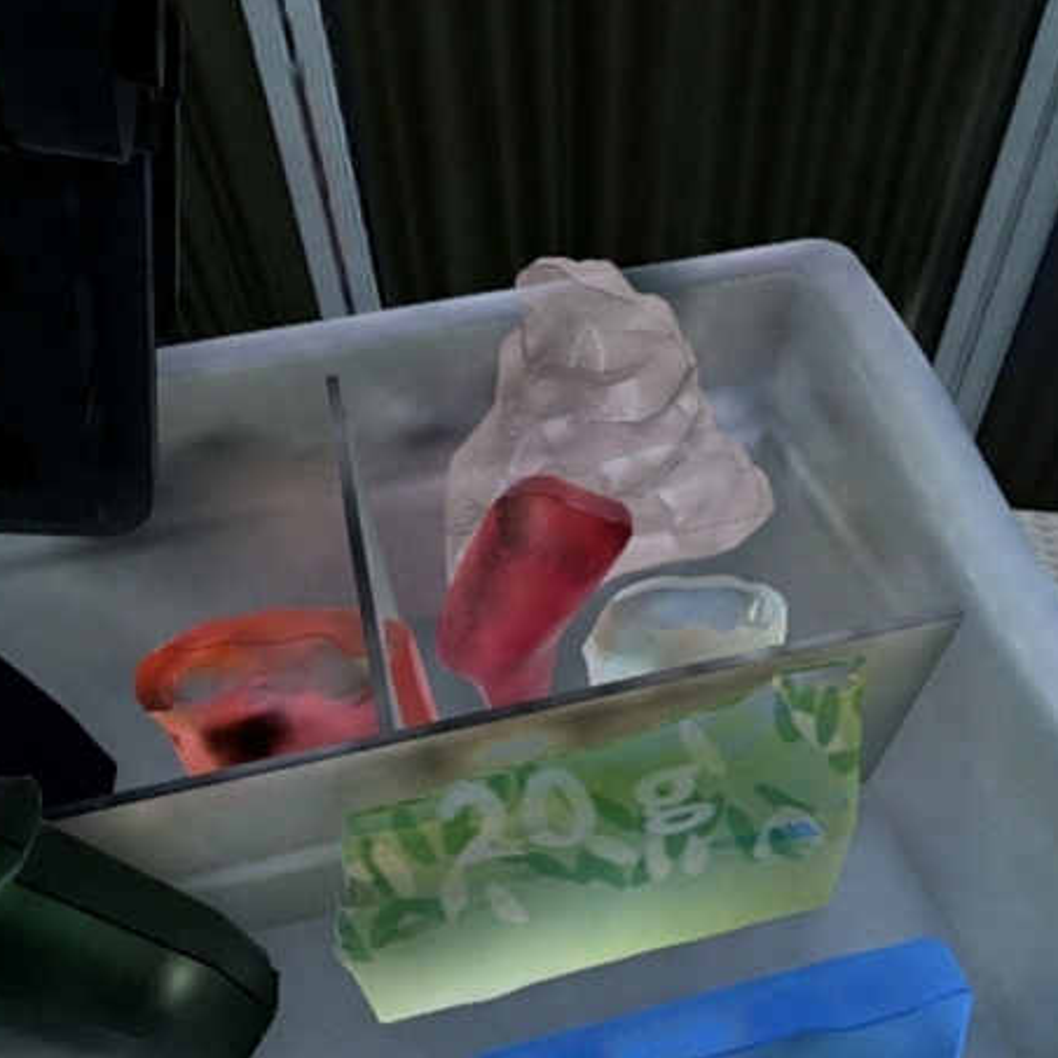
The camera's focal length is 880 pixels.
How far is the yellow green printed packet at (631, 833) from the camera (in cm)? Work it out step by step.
Actual size ≈ 5.2 cm
Endpoints: (337, 915), (858, 771)
Size in pixels = sqrt((858 - 337)^2 + (915 - 771)^2) = 541 px
Depth = focal length * actual size / size in pixels = 880 * 5.2 / 541 = 8.5 cm
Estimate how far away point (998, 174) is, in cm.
54.5
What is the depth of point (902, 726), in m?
0.104
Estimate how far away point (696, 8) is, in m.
0.475
